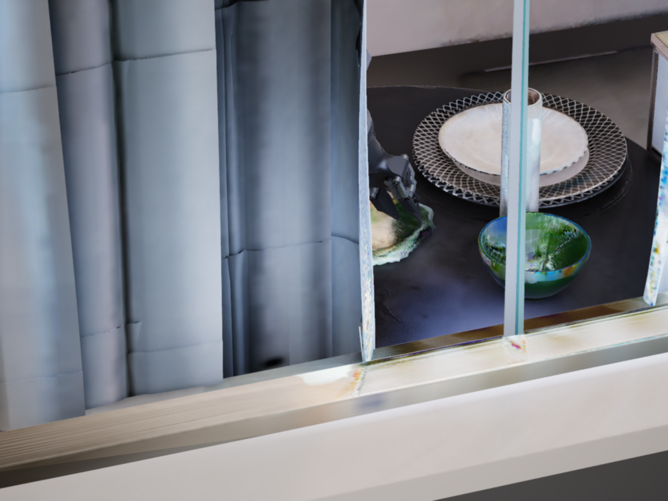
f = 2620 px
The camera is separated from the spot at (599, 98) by 16.7 ft.
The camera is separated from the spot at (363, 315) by 9.0 ft.
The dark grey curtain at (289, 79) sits 8.9 ft from the camera.
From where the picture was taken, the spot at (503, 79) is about 16.9 ft away.
